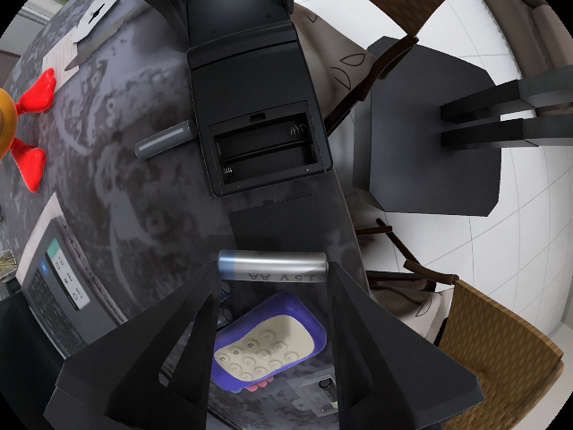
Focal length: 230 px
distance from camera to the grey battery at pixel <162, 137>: 139 millimetres
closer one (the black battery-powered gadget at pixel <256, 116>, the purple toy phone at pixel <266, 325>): the black battery-powered gadget
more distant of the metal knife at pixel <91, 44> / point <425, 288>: point <425, 288>
